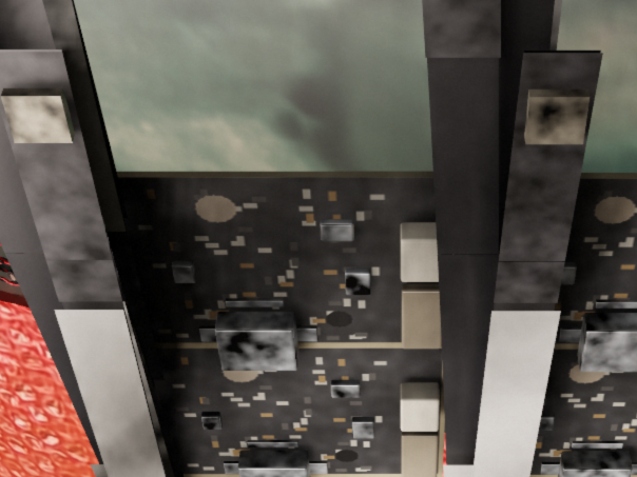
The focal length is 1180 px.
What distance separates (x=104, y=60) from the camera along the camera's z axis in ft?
0.95

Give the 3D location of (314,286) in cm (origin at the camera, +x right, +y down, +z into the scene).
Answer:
(0.0, 0.5, 11.2)

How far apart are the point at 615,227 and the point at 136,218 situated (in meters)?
0.04

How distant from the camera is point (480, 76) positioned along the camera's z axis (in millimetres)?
83

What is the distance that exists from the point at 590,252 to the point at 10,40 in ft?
0.17

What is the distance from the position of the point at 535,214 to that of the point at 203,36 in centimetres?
18.7

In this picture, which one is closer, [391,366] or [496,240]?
[496,240]

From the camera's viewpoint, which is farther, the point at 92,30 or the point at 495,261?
the point at 92,30

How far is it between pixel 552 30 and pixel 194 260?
41 millimetres

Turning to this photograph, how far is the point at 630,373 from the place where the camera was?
119mm

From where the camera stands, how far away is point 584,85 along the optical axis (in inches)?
3.10

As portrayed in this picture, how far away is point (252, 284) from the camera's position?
11.3 centimetres

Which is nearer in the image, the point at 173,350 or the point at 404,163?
the point at 173,350

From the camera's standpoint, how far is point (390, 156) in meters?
0.26

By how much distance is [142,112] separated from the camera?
0.29 meters

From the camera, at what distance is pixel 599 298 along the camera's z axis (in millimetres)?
111

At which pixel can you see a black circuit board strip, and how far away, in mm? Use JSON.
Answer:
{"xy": [558, 398], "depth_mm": 122}

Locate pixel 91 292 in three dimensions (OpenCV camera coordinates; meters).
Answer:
(-0.018, 0.004, 0.097)
